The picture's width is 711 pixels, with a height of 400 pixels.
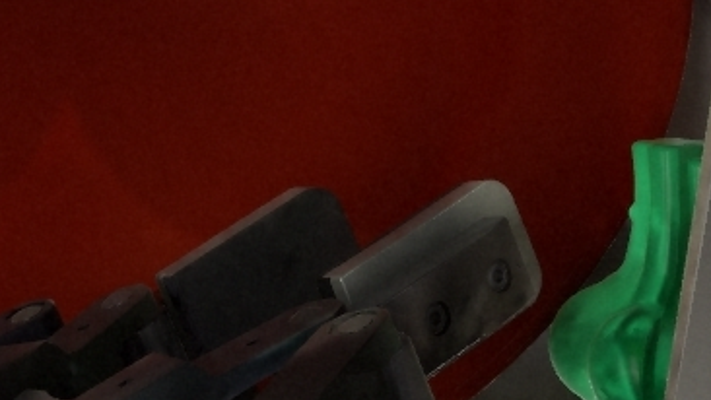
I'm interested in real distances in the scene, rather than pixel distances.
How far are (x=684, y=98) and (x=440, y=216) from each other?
0.503 ft

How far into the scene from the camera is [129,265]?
511mm

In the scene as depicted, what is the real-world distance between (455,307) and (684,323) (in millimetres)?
37

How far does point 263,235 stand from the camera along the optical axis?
1.387ft

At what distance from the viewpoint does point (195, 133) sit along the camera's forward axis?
0.525m

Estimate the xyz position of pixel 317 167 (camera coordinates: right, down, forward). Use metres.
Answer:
(-0.008, -0.006, 0.519)

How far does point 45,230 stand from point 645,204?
12.5 centimetres

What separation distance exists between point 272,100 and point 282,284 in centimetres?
10.8

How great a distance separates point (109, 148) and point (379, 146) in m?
0.055

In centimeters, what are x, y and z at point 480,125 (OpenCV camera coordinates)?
(2.5, -1.5, 50.8)

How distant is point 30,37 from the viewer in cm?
53.9

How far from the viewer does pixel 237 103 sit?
528 millimetres

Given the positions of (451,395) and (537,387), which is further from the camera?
(537,387)

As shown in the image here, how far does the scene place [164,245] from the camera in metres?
0.513

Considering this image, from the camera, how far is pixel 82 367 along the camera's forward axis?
39.6cm

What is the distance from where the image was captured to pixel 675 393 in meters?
0.417

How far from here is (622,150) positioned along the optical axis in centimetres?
49.1

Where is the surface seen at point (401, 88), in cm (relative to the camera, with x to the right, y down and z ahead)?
(0.9, -2.3, 52.7)

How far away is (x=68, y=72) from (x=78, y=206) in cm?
3.3
